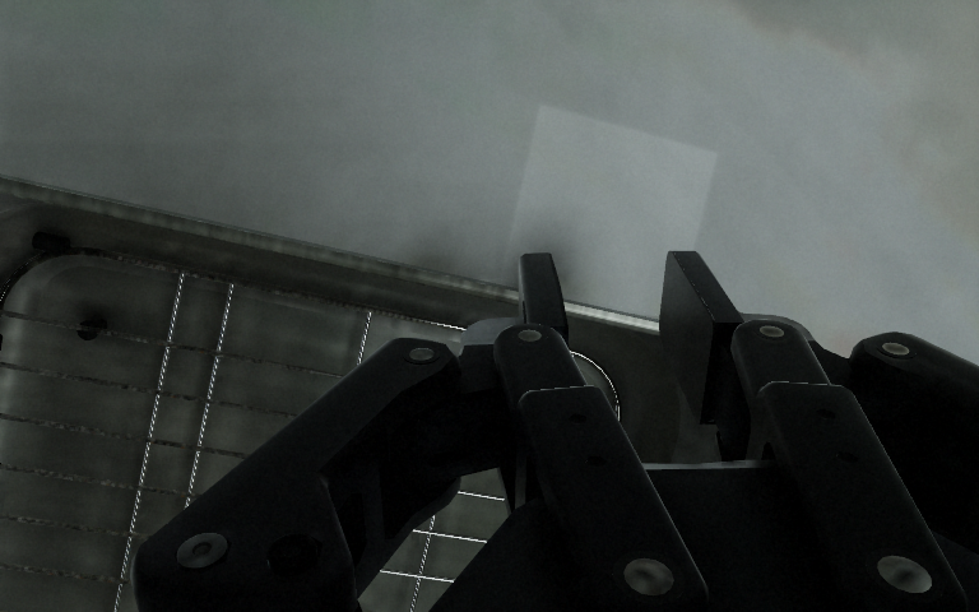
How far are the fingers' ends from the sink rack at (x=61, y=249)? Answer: 332 mm
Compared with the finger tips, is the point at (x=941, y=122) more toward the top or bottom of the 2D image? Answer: top
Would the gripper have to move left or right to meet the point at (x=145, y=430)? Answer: left
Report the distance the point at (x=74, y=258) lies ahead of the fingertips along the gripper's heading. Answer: 231 mm
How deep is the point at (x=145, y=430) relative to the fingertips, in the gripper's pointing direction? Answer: 207 mm
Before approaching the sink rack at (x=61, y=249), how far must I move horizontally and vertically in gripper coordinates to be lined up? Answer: 243 mm to the left and 76 mm down
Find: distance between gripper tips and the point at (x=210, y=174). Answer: 104 mm
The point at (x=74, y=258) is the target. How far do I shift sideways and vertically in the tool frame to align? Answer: 247 mm to the left and 89 mm down
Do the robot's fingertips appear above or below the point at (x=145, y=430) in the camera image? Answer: above
